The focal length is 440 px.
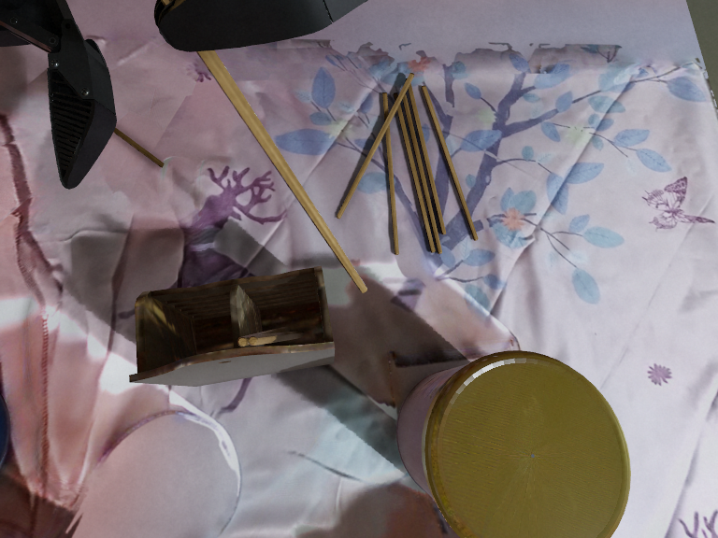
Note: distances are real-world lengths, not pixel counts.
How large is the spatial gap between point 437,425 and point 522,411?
56 millimetres

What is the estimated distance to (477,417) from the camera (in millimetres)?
284

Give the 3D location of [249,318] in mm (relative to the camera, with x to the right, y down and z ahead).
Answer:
(-94, 42, 379)

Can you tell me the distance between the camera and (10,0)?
26.3cm

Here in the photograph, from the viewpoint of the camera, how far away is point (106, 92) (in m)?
0.283

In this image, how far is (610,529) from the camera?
269mm

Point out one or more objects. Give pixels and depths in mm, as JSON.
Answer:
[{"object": "brown wooden chopstick holder", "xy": [180, 328], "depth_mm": 402}, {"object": "tan bamboo chopstick", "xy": [218, 72], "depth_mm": 165}]

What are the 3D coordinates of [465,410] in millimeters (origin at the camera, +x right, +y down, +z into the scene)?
(68, 91, 285)

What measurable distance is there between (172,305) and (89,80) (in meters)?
0.185

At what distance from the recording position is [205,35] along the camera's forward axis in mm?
145

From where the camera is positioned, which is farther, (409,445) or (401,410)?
(401,410)

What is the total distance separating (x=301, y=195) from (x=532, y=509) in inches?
9.12

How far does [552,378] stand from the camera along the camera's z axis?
29.3 cm

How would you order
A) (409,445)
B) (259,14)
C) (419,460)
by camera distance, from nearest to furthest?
(259,14) < (419,460) < (409,445)

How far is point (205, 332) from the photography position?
17.60 inches

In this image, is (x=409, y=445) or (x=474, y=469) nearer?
(x=474, y=469)

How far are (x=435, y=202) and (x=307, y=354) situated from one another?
265mm

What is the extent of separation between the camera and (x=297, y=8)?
135mm
